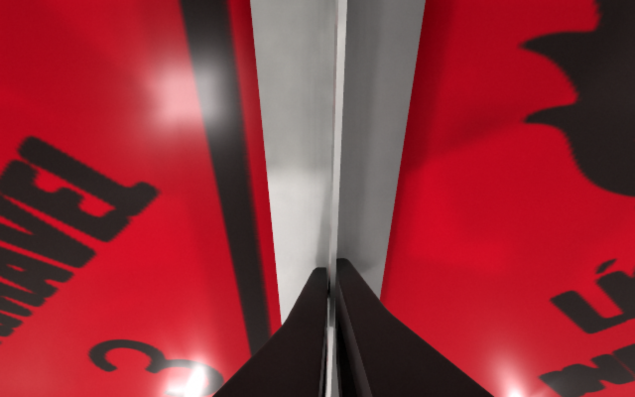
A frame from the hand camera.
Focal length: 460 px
- Where along the depth axis is the spot at (273, 355), counting from the camera? Answer in a sentence.
- From the lens, the spot at (273, 355) is about 2.9 inches away.
- Tell me the distance from the viewpoint to the spot at (501, 222). Answer in a sentence.
- The estimated depth of the spot at (501, 222) from the camera is 5.5 inches.
- Quick one: depth of the spot at (5, 232)? Answer in a sentence.
- The spot at (5, 232) is at a depth of 5.6 inches.
- Depth reading at the spot at (492, 82)? Answer in a sentence.
- Looking through the camera, the spot at (492, 82) is about 4.2 inches away.
- What distance is the spot at (405, 179) from the camera at? Answer in a sentence.
- The camera depth at the spot at (405, 179) is 5.0 inches.
- I'd like to know the distance between the spot at (281, 292) and the spot at (5, 232). Answer in a sentence.
- The 3D distance between the spot at (281, 292) and the spot at (5, 232) comes to 3.4 inches.
- Compute the depth of the spot at (281, 292) in camera coordinates. Answer in a sentence.
- The distance from the camera to the spot at (281, 292) is 5.0 inches.
- What's the distance from my viewpoint to the spot at (632, 248)? Answer in a sentence.
- Relative to the camera, the spot at (632, 248) sits at a depth of 5.8 inches.
